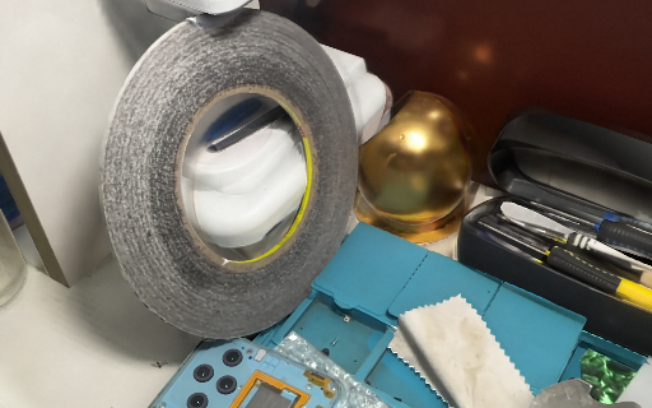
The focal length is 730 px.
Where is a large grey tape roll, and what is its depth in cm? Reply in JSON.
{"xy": [141, 170], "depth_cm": 29.5}
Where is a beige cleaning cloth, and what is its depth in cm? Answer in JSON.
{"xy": [453, 347], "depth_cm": 33.6}
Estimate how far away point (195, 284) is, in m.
0.324
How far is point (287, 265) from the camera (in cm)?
36.2
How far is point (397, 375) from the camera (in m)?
0.343
